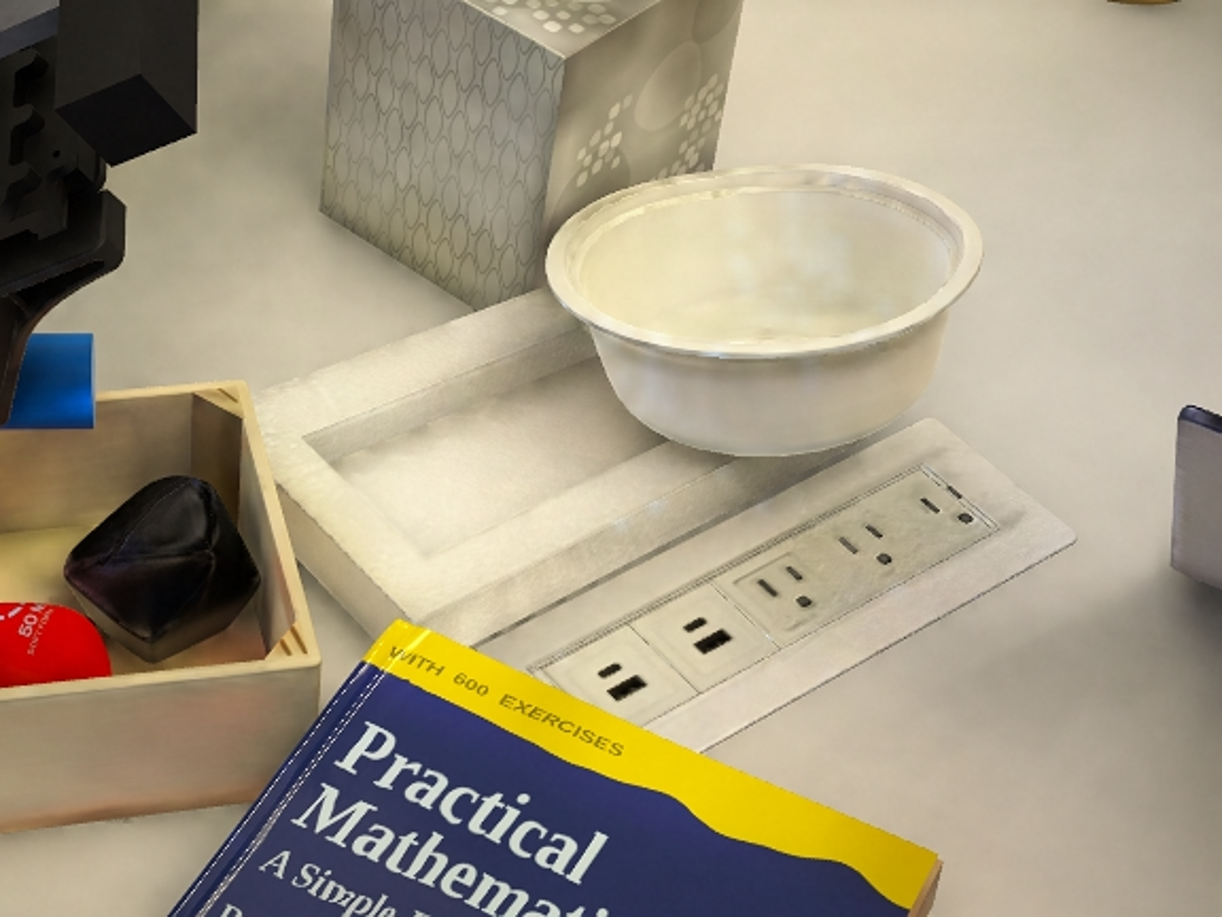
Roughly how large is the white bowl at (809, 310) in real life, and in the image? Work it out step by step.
Actual size ≈ 12.7 cm
Opposite edges: (568, 309), (948, 309)
Apparent size = 948 − 568 = 380 px
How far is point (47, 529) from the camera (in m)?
0.927
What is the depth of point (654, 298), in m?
1.002
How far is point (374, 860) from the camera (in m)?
0.778
